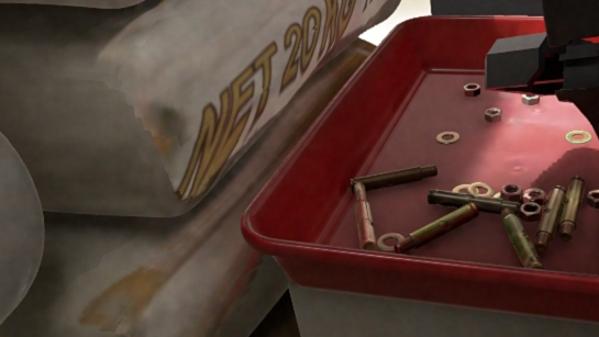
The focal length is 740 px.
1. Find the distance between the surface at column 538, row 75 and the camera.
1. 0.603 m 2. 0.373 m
2.
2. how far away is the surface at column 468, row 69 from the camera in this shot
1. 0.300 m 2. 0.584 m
2.
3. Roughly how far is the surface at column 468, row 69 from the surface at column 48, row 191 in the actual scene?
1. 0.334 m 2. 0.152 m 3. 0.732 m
1.
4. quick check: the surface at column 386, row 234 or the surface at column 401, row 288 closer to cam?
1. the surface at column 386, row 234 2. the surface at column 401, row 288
2.
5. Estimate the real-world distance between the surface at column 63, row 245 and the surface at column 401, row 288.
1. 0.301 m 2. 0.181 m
2.
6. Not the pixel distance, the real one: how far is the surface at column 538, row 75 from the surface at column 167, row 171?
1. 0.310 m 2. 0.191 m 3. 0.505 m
2.
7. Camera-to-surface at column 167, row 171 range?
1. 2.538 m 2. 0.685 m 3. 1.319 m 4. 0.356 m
4.
